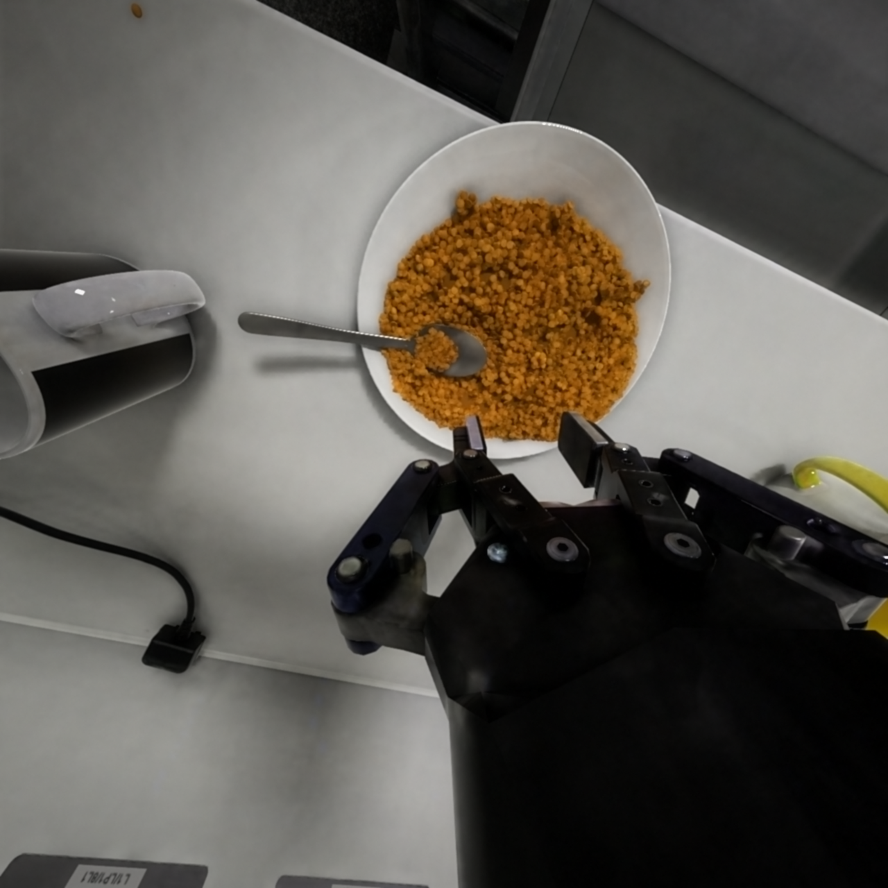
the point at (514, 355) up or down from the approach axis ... up
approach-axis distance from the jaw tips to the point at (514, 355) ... 2.4 inches
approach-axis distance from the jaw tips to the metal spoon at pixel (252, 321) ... 1.6 inches
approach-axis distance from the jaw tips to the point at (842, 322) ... 3.0 inches
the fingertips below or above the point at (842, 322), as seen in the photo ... below
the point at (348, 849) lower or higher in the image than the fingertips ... lower
